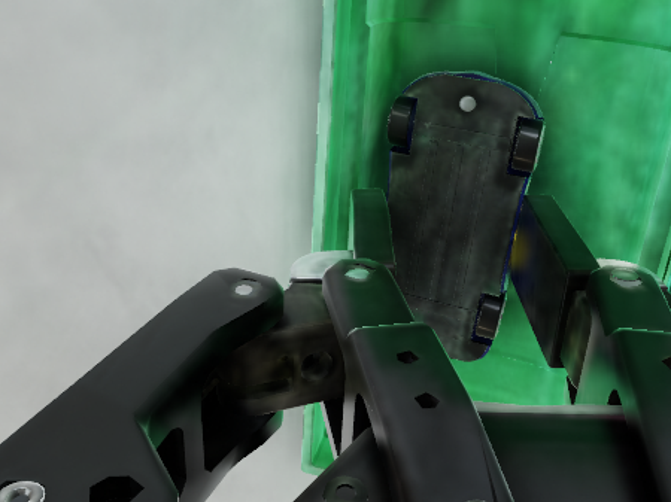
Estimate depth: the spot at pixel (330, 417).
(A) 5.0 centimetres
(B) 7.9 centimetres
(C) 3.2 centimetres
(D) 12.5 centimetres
(D) 12.5 centimetres

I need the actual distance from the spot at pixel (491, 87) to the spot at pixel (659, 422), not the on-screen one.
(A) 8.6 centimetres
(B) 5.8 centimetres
(A) 8.6 centimetres

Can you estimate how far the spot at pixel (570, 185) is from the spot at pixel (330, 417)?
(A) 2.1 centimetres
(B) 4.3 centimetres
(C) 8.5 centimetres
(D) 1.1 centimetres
(C) 8.5 centimetres

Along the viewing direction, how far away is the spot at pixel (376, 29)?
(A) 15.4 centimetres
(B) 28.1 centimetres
(A) 15.4 centimetres

